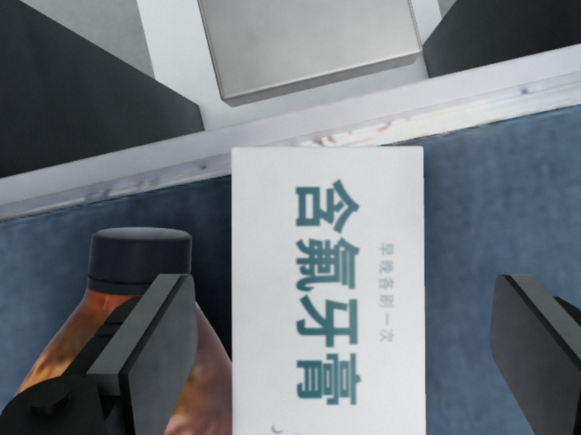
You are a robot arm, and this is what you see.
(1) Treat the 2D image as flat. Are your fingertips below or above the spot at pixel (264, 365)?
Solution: In the 2D image, the fingertips are above the spot at pixel (264, 365).
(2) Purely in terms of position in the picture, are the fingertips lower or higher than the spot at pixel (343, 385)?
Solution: In the picture, the fingertips appear higher than the spot at pixel (343, 385).
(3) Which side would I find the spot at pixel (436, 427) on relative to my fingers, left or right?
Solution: Going by the photo, right.
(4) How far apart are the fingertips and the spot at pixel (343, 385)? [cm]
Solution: Estimated at 4.2 centimeters.
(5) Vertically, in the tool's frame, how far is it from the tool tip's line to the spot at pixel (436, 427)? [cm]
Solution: You need 8.3 centimeters down.
